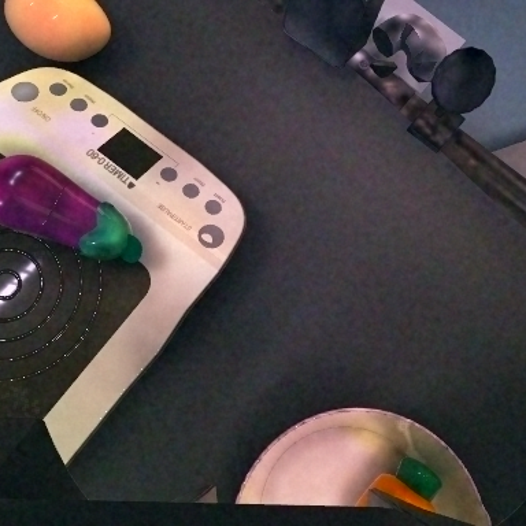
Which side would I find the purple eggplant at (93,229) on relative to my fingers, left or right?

Left

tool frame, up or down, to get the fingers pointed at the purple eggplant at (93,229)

Up

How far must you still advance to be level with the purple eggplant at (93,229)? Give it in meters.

About 0.080 m

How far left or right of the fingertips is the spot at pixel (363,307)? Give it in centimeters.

4.3 cm right

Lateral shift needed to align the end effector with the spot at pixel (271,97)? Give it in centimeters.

1.2 cm left

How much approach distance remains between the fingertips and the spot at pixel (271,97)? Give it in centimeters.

About 18.7 cm

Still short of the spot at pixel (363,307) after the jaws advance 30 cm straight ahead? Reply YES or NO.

NO

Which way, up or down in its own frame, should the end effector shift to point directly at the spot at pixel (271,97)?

Up

